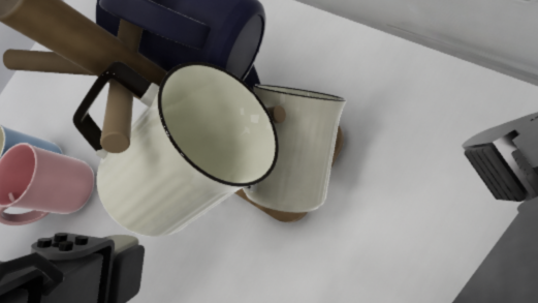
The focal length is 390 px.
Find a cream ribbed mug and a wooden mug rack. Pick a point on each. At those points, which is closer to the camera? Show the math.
Cream ribbed mug: pixel (183, 139), depth ≈ 29.1 cm
Wooden mug rack: pixel (41, 9), depth ≈ 18.0 cm
Compare the depths: 18.0 < 29.1
Answer: wooden mug rack
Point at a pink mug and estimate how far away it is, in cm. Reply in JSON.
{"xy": [29, 177], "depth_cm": 53.3}
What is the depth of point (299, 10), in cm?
50.5
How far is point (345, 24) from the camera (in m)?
0.471
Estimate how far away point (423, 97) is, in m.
0.403
